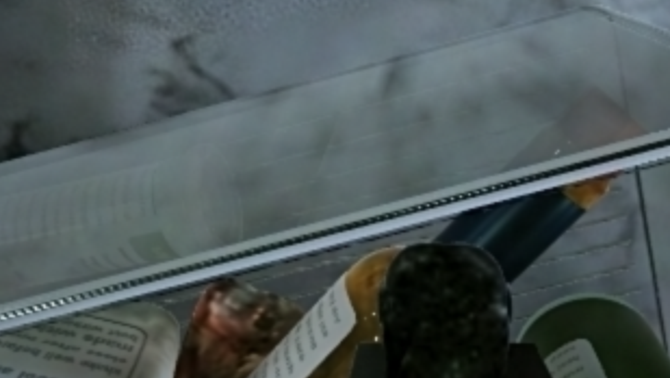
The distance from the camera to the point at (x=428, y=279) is 15.2cm.
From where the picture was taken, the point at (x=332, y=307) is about 21.0cm away.
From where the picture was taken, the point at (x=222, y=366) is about 24.5cm away.
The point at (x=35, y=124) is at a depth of 24.2cm.
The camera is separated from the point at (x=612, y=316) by 22.0cm.
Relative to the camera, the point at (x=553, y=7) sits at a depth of 21.3cm.
